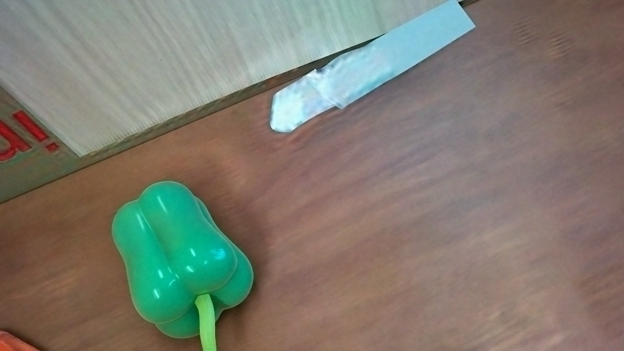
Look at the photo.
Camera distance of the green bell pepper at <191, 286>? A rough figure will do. approx. 25 cm
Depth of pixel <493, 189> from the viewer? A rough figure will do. approx. 28 cm
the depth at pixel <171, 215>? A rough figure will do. approx. 27 cm
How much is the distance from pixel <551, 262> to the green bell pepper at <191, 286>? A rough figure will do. approx. 14 cm
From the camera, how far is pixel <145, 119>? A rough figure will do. approx. 33 cm
